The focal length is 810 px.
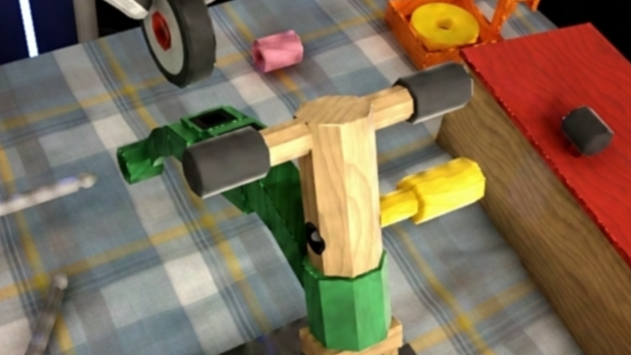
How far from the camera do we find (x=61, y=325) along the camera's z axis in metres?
0.368

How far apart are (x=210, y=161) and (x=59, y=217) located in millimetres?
220

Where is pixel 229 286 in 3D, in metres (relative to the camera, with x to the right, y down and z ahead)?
(-0.042, 0.053, 0.396)

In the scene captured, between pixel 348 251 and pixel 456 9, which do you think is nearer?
pixel 348 251

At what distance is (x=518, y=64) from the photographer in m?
0.425

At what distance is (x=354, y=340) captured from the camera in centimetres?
26.4

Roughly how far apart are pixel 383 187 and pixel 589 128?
11.7 cm

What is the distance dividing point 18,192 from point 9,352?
0.096 m

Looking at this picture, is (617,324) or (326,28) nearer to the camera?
(617,324)

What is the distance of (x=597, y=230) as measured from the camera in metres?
0.366

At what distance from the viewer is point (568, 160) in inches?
15.00

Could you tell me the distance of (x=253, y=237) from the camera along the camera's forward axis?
1.366ft

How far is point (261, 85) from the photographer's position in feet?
1.634

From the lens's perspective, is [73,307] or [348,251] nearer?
[348,251]

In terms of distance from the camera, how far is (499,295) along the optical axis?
1.352 feet

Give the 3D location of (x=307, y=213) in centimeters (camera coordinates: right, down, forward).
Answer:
(-0.3, 1.1, 25.2)

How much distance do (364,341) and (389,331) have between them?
0.59 inches
